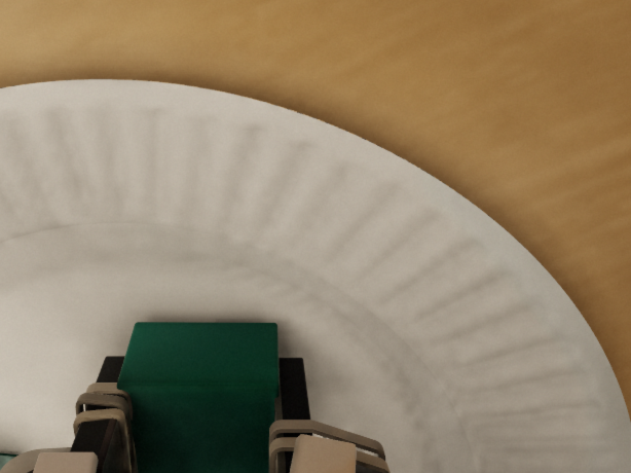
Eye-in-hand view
closest to cam between the point at [532, 466] and the point at [511, 44]? Answer in a sentence.

Pretty sure it's the point at [511, 44].

closest to cam between the point at [554, 214] and the point at [78, 424]? Answer in a sentence.

Pretty sure it's the point at [78, 424].

What's the distance from my viewpoint to the point at [511, 214]? Give it in millimetres. Answer in a sentence.

It's roughly 161mm from the lens.

How far does the camera sit from the point at [493, 68]? Give it in millimetres. Answer in a sentence.

Its depth is about 146mm.

Does the point at [458, 101] lie beyond 70mm of the camera?

yes

